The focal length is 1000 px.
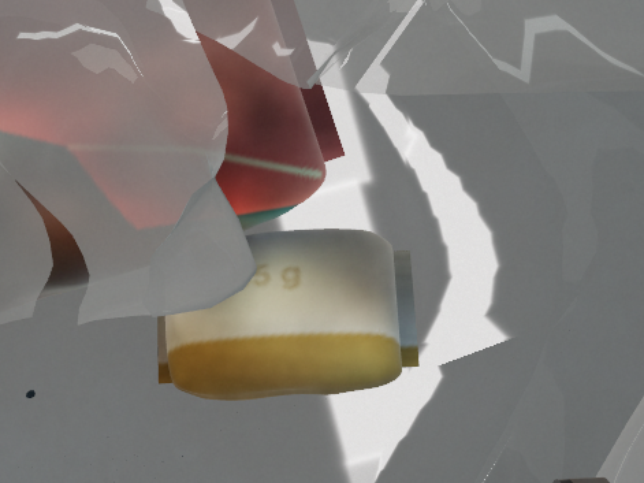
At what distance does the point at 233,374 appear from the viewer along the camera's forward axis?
22.0 cm

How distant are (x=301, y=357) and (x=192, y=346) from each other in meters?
0.02

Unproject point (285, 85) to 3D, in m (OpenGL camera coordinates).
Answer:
(-0.008, 0.033, -0.214)

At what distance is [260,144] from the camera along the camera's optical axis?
0.681 feet

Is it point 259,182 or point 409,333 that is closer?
point 259,182

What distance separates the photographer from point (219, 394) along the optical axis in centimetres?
23.1

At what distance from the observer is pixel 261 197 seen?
0.701ft

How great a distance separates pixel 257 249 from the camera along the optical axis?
8.59 inches

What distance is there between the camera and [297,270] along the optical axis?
0.702 feet

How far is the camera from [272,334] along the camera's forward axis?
212 mm

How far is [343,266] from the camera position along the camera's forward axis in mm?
216

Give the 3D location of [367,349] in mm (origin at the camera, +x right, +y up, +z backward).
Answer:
(10, -23, -217)

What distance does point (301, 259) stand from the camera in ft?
0.71

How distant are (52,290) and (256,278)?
47 millimetres

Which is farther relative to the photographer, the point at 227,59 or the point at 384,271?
the point at 384,271

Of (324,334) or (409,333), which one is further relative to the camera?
(409,333)

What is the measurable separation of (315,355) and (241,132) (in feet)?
0.16

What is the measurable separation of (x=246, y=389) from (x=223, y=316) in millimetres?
22

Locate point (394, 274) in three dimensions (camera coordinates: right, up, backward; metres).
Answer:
(0.017, -0.008, -0.237)

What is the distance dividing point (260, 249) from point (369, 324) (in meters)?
0.03
